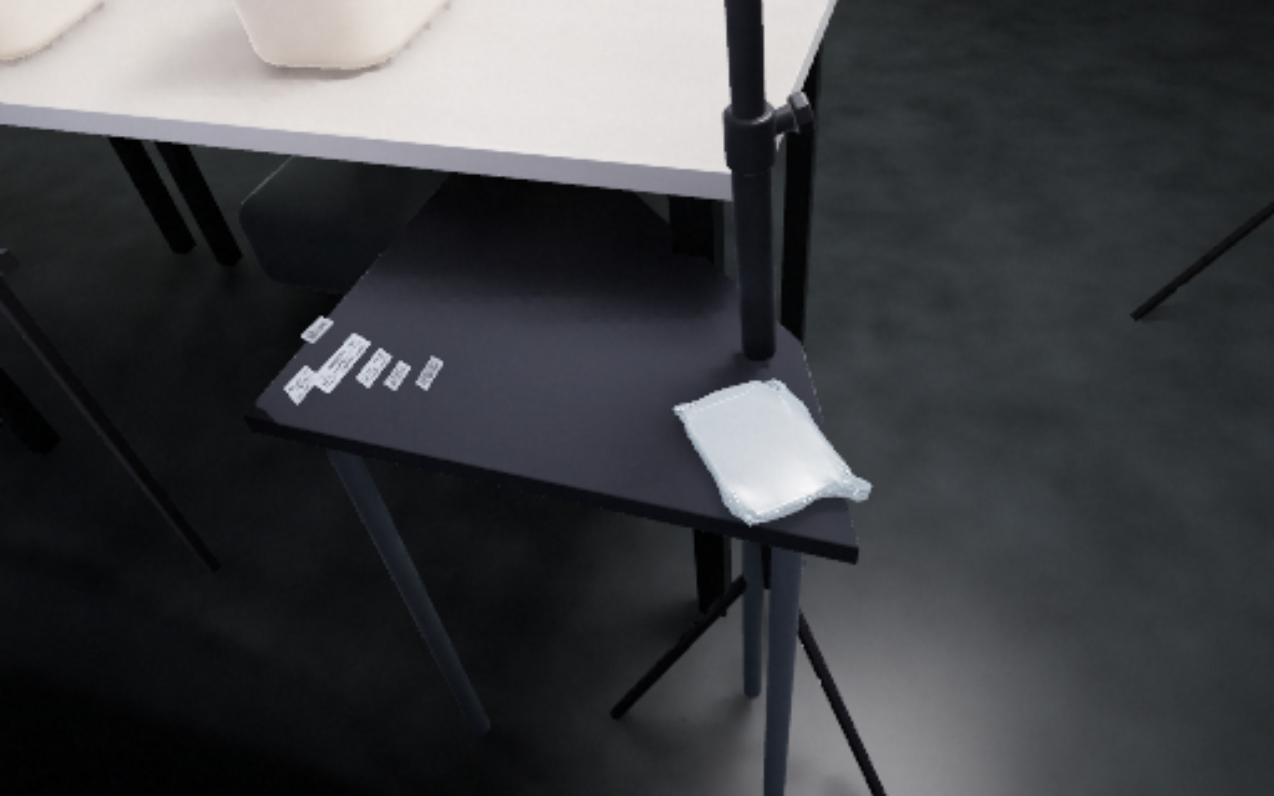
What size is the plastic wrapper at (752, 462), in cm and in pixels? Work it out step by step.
True span ≈ 8.4 cm
Endpoints: (716, 482), (816, 427)
Span in the image = √((816 − 716)² + (482 − 427)²) = 114 px
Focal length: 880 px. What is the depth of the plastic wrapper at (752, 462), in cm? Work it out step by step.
Depth = focal length × true span / span in the image = 880 × 8.4 / 114 = 64.8 cm
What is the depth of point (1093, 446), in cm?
139.7
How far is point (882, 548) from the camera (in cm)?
130.1
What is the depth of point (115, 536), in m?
1.448
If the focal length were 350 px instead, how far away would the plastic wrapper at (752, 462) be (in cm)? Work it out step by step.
Depth = focal length × true span / span in the image = 350 × 8.4 / 114 = 25.8 cm
